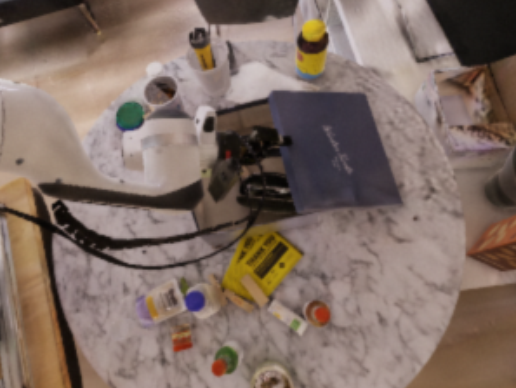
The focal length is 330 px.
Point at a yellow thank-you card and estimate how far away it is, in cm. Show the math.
Location: (275, 247)
Edges: (253, 279), (288, 240)
Apparent size = sqrt((288 - 253)^2 + (279 - 240)^2) = 52 px
True size ≈ 12.3 cm
Depth = focal length * true size / apparent size = 330 * 12.3 / 52 = 78.1 cm
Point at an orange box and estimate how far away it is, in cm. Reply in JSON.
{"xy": [502, 244], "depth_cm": 71.5}
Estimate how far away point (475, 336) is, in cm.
130.0
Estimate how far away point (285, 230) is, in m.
0.817
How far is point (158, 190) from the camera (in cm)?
51.2
